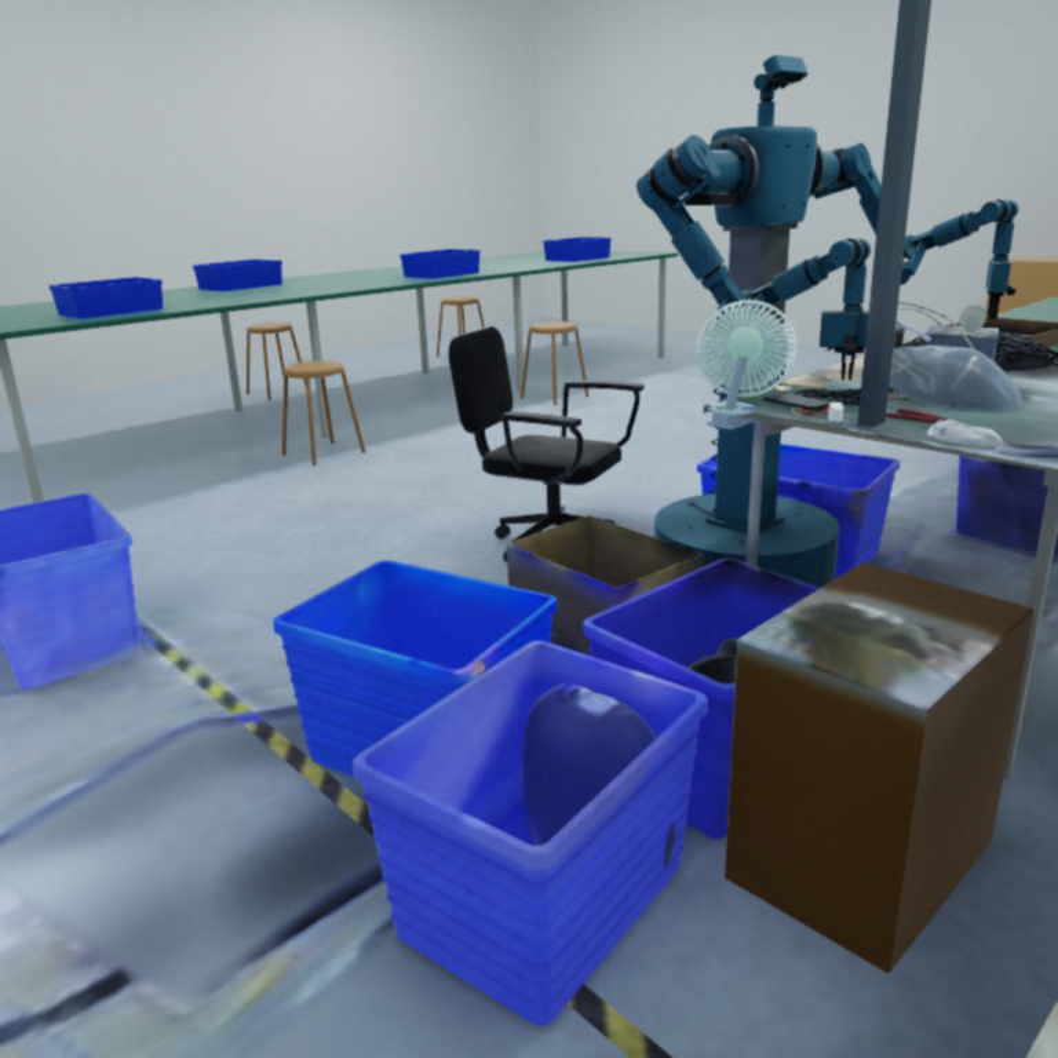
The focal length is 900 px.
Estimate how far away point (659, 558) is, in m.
2.49
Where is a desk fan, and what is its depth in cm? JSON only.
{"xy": [736, 336], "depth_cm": 199.5}
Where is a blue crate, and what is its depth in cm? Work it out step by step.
Position in the image: (469, 784)
Endpoints: (408, 944), (634, 671)
Size in the image = sqrt((634 - 408)^2 + (944 - 671)^2) = 354 px
Real size ≈ 64.8 cm
Depth = focal length * real size / size in the image = 900 * 64.8 / 354 = 164.7 cm
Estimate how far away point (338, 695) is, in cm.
201.9
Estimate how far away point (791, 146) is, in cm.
233.0
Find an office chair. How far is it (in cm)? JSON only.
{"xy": [489, 396], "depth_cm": 333.4}
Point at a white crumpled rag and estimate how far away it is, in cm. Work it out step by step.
Position in the image: (960, 436)
Endpoints: (930, 427), (1002, 441)
Size in the image = sqrt((1002 - 930)^2 + (441 - 427)^2) = 73 px
Real size ≈ 13.8 cm
Depth = focal length * real size / size in the image = 900 * 13.8 / 73 = 170.1 cm
